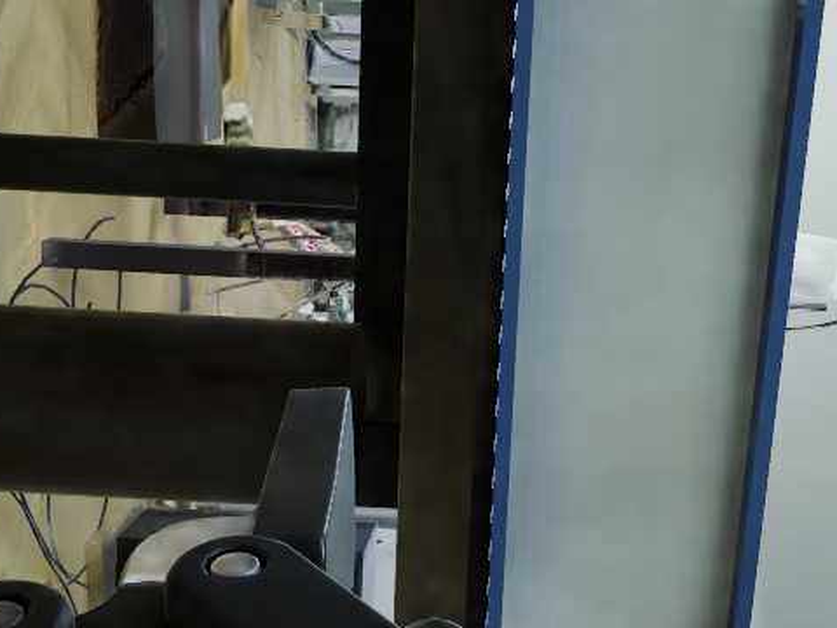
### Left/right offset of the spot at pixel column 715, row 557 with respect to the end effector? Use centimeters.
Right: 1.5 centimeters

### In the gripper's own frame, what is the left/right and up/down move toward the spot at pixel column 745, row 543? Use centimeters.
Right: 1.8 centimeters and down: 3.4 centimeters

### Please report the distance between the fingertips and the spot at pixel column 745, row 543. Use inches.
1.8 inches

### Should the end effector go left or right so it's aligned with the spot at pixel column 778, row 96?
Right

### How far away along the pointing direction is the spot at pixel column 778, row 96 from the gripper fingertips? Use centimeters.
3.2 centimeters

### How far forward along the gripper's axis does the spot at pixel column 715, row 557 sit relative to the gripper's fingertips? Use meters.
0.030 meters

